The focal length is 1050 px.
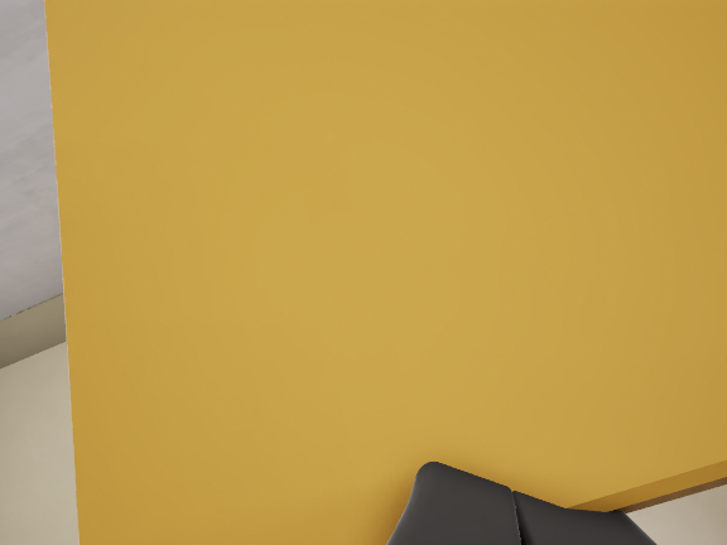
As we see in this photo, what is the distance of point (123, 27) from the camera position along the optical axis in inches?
4.83

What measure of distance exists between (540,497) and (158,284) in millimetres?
46

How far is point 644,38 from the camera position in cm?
9.2

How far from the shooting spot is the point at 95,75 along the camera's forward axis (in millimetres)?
122

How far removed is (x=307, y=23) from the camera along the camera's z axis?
11.0 centimetres

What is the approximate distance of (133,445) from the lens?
101 mm

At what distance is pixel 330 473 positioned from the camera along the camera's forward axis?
0.298 feet

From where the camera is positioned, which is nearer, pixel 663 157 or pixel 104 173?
pixel 663 157

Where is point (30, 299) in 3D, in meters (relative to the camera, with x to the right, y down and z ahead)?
(-0.435, 0.035, 1.363)

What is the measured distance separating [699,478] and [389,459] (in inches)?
0.99

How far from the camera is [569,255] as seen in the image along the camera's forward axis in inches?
3.46

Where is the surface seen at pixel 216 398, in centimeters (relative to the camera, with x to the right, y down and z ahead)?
(-1.4, 1.2, 9.9)

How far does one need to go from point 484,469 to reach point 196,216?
4.1cm

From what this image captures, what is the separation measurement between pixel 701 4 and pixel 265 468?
56 millimetres

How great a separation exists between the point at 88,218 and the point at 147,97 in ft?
0.049

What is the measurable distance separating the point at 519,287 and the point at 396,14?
33mm

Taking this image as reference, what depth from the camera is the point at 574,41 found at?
9.5 centimetres

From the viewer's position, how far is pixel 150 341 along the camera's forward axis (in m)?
0.105

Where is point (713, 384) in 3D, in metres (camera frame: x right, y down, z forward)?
(0.026, 0.008, 0.079)

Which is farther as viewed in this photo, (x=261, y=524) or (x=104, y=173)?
(x=104, y=173)

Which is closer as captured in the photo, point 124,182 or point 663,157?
point 663,157
